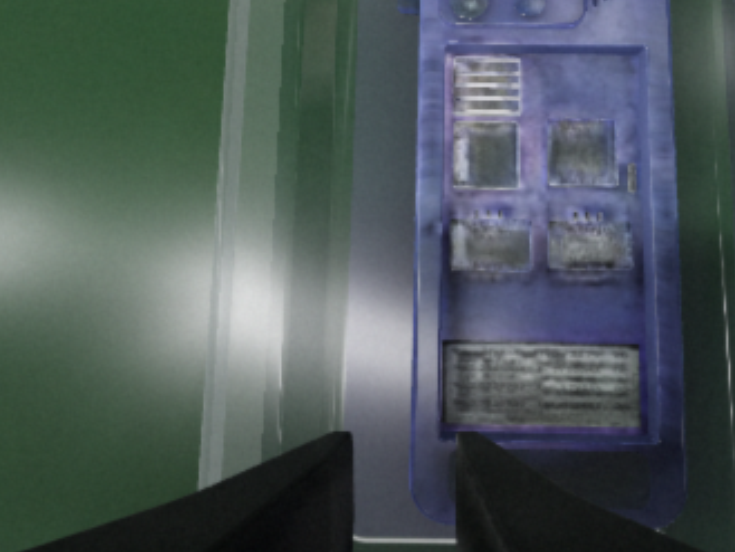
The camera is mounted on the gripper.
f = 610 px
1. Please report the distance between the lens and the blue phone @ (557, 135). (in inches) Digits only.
4.9
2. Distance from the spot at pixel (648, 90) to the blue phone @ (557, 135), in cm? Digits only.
2.1
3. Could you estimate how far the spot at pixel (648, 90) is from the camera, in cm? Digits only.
11.7
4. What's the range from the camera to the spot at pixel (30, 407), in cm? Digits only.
15.4
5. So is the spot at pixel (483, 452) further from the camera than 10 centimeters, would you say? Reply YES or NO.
NO
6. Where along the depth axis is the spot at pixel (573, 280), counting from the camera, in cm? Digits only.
12.6
